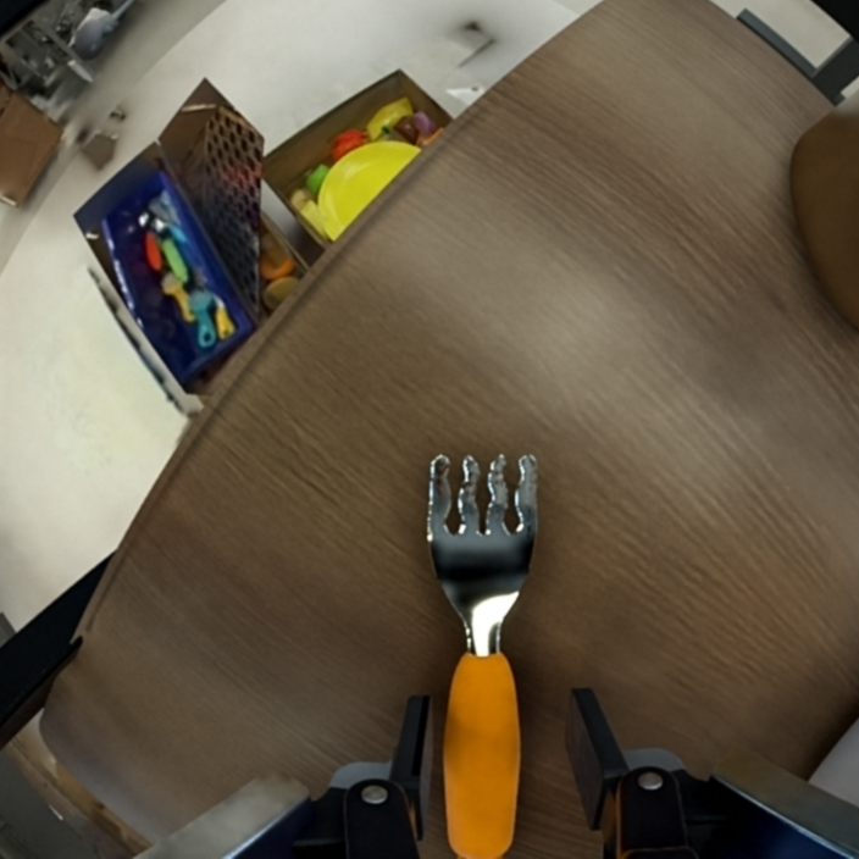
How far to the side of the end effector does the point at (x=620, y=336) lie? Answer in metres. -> It comes to 0.032 m to the right.
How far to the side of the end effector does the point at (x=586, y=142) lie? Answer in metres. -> It comes to 0.026 m to the right.
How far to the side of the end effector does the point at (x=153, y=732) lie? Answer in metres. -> It comes to 0.125 m to the left.
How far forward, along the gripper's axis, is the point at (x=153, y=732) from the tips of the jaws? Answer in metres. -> I'd say 0.005 m.
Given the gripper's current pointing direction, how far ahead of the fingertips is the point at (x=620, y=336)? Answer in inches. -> 0.3 in ahead.
